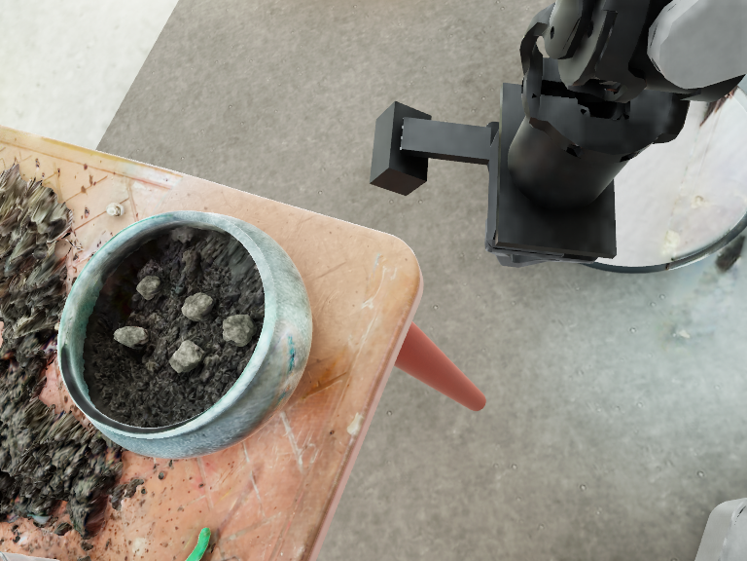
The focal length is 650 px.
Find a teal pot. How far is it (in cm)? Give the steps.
Location: (105, 389)
Opposite edges: (94, 425), (277, 242)
Size in the image = √((277 - 94)² + (425 - 242)²) = 259 px
True size ≈ 23.5 cm
Distance = focal length · true size / size in the image = 650 · 23.5 / 259 = 59.0 cm
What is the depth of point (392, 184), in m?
0.358
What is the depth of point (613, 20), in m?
0.225
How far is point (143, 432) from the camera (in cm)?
56.7
